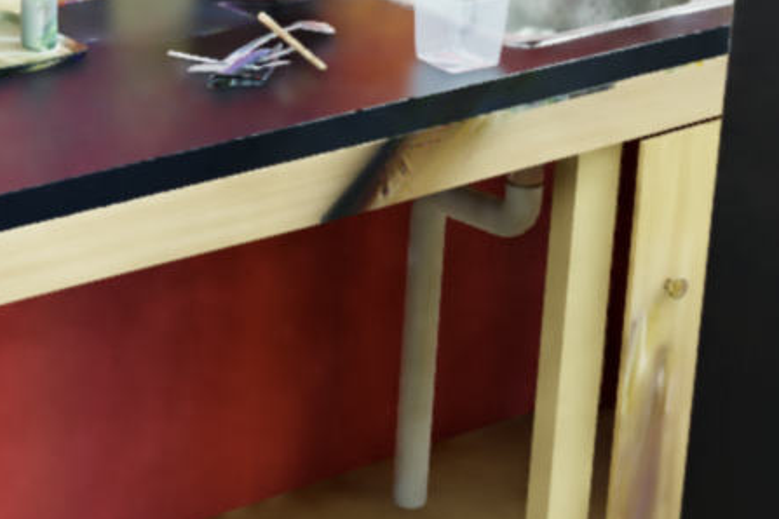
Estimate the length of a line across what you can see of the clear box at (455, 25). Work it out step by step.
Real span ≈ 9.6 cm
Edges: (415, 25), (505, 25)
Apparent span = 505 − 415 = 90 px
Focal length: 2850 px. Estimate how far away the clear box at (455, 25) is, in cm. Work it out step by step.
Depth = focal length × real span / apparent span = 2850 × 9.6 / 90 = 304.0 cm
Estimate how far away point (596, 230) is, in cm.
321.5
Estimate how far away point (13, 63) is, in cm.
297.6
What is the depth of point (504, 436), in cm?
388.9
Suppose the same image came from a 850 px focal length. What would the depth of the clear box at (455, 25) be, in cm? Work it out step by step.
Depth = focal length × real span / apparent span = 850 × 9.6 / 90 = 90.7 cm
